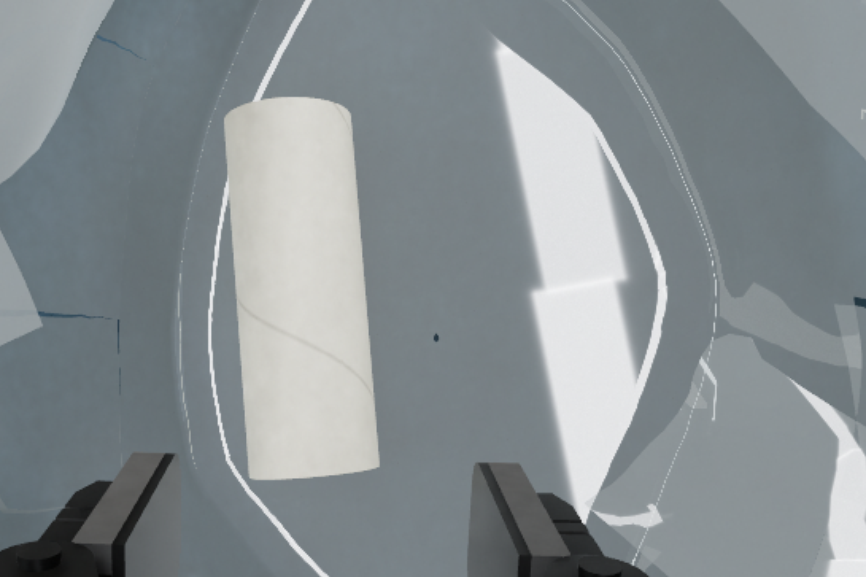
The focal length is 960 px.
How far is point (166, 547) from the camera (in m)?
0.144
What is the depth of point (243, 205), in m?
0.277
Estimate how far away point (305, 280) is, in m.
0.270
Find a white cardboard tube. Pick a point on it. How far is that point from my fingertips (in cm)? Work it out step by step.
Where the fingertips would meet: pixel (324, 525), depth ≈ 15.2 cm
White cardboard tube: pixel (274, 143), depth ≈ 27.3 cm
Ahead = object depth - fingertip depth = 27.3 - 15.2 = 12.1 cm
Right of the fingertips ≈ -1.9 cm
Down from the fingertips ≈ -8.3 cm
Total distance = sqrt(ahead^2 + right^2 + down^2) = sqrt(12.1^2 + (-1.9)^2 + (-8.3)^2) = 14.8 cm
